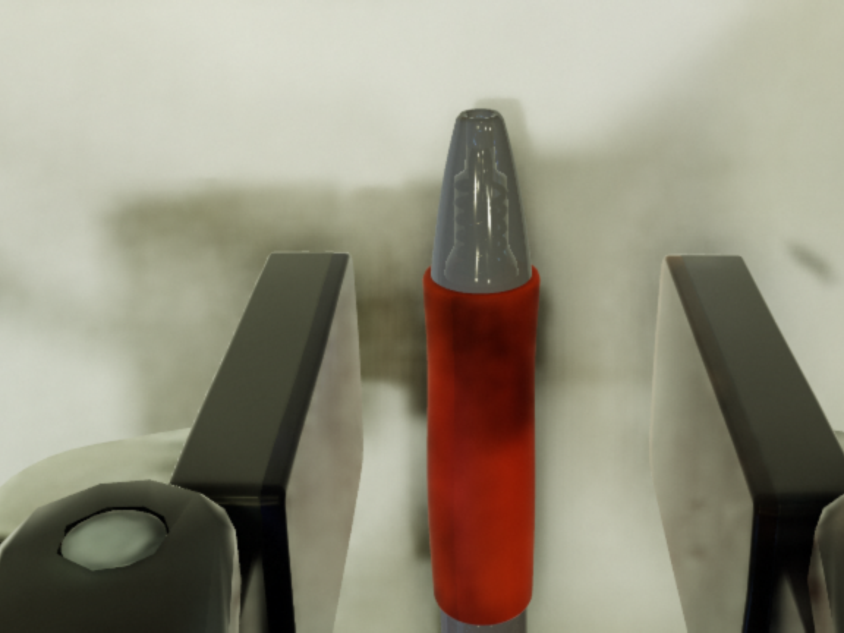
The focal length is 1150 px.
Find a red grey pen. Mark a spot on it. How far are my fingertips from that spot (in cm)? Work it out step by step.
Where the fingertips would meet: pixel (506, 359), depth ~ 10.4 cm
Red grey pen: pixel (472, 588), depth ~ 12.0 cm
Forward = object depth - fingertip depth = 12.0 - 10.4 = 1.6 cm
Right of the fingertips ~ -0.3 cm
Down from the fingertips ~ 2.5 cm
Straight-line distance = sqrt(forward**2 + right**2 + down**2) = sqrt(1.6**2 + (-0.3)**2 + 2.5**2) = 3.0 cm
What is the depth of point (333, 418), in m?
0.086
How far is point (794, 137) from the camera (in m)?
0.113
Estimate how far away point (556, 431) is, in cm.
12.6
